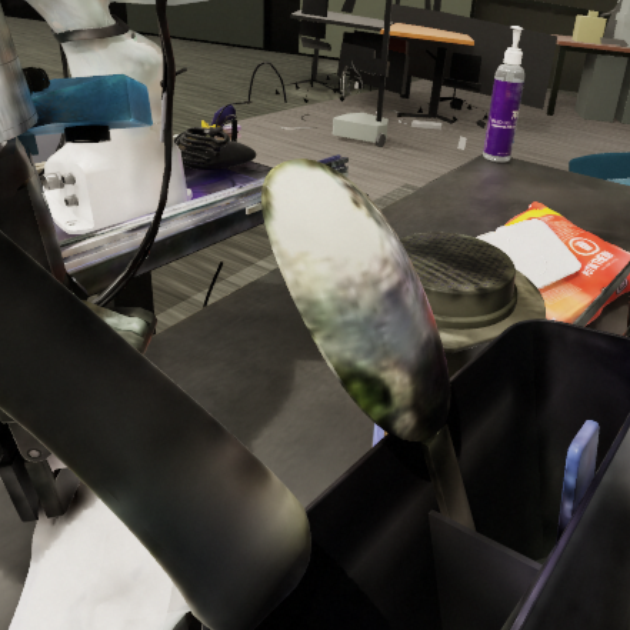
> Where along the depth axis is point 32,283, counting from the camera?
Approximately 8.4 centimeters.
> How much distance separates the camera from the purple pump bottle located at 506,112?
Approximately 81.4 centimeters.
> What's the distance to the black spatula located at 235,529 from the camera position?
Approximately 11.1 centimeters.
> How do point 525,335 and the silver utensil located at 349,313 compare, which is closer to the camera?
The silver utensil located at 349,313.
